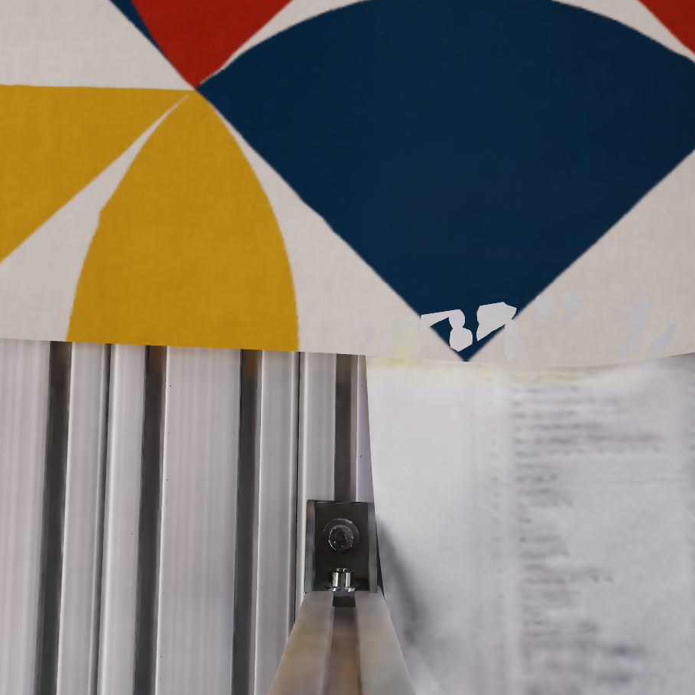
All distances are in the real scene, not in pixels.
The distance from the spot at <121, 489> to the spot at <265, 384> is 0.073 m.
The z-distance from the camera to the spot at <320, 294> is 0.474 m.
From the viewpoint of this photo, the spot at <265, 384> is 0.473 m away.
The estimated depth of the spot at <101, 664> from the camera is 0.459 m.
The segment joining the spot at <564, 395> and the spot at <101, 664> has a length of 0.216 m.
